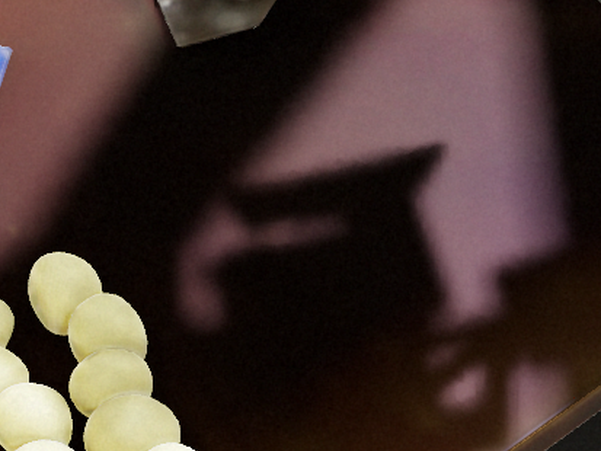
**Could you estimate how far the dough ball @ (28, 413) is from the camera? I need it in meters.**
2.14

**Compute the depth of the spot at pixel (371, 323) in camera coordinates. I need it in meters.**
2.19

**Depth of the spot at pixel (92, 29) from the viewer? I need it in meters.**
2.29

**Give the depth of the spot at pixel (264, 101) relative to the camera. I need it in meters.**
2.26

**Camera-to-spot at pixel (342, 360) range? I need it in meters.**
2.18

